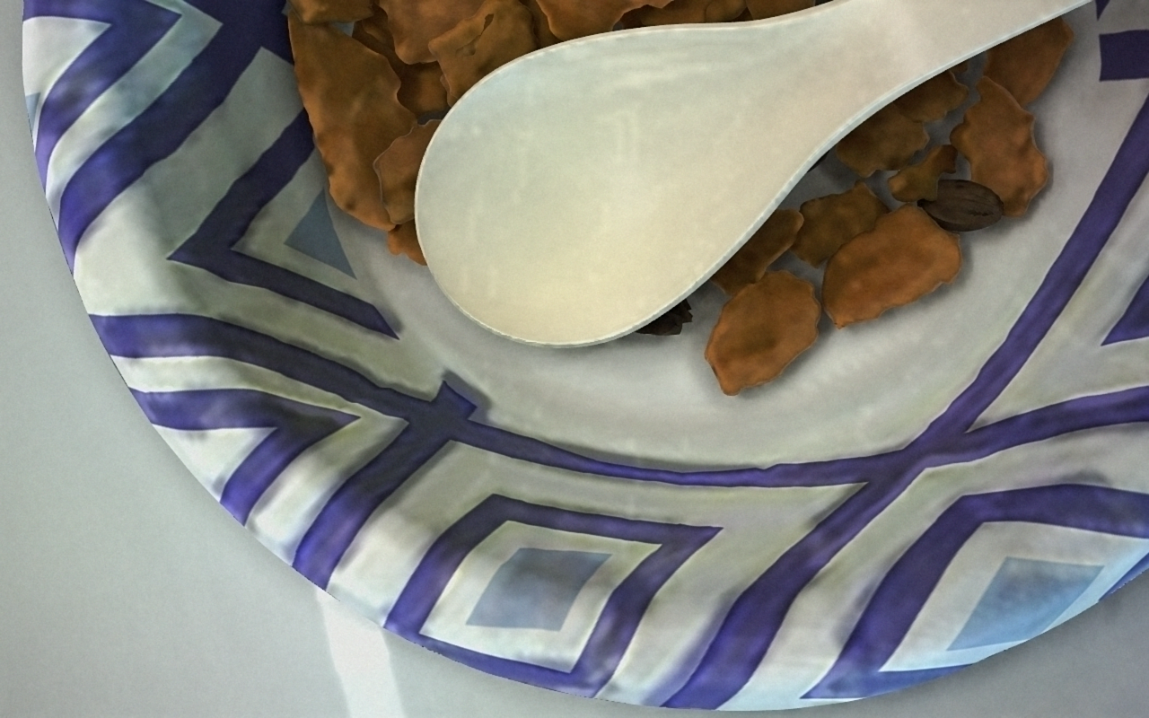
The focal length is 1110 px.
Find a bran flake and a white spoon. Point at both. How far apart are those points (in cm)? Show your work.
Bran flake: pixel (741, 361), depth: about 14.6 cm
White spoon: pixel (587, 194), depth: about 14.2 cm
Offset across the image: about 2.9 cm
Depth offset = 14.6 - 14.2 = 0.4 cm
Straight-line distance = sqrt(offset across the image^2 + depth offset^2) = sqrt(2.9^2 + 0.4^2) = 2.9 cm
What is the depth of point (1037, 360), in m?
0.132
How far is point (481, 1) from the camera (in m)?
0.140
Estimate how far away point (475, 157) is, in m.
0.140
